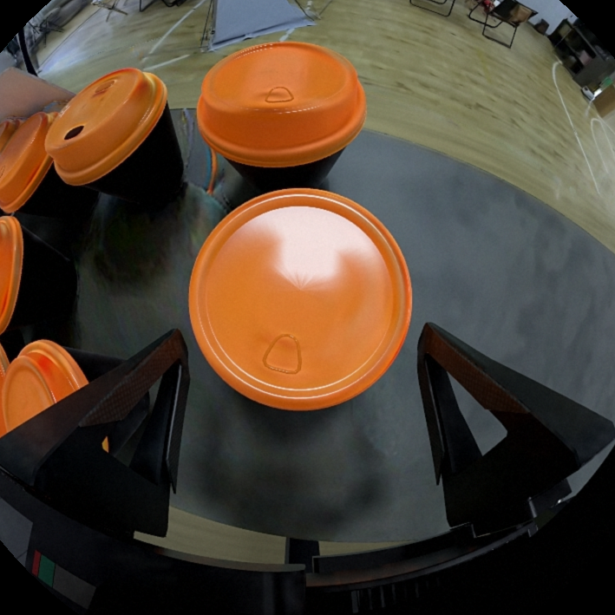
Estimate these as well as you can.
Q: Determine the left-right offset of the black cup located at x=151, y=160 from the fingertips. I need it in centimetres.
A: left by 9 centimetres
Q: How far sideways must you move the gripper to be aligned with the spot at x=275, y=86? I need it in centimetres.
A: left by 1 centimetre
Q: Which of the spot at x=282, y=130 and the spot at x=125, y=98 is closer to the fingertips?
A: the spot at x=282, y=130
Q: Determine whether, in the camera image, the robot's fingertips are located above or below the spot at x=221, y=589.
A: above
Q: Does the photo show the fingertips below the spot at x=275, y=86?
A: yes
